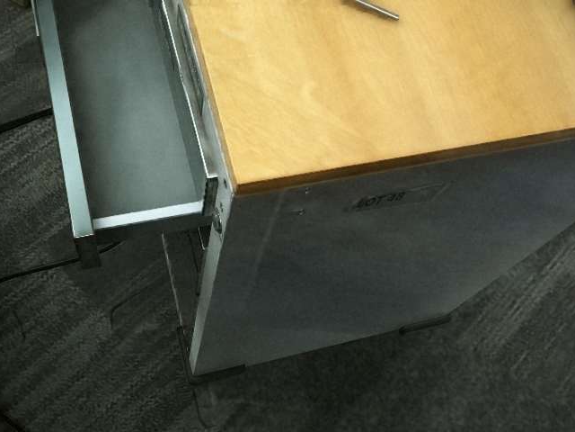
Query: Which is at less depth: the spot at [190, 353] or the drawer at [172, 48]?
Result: drawer at [172, 48]
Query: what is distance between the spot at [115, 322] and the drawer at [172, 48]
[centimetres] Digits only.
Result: 82.4
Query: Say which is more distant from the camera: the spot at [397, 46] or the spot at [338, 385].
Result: spot at [338, 385]
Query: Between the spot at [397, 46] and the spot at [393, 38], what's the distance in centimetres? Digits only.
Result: 0.8
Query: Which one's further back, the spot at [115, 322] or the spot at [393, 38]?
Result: spot at [115, 322]
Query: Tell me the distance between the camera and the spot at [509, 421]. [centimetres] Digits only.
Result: 133.3
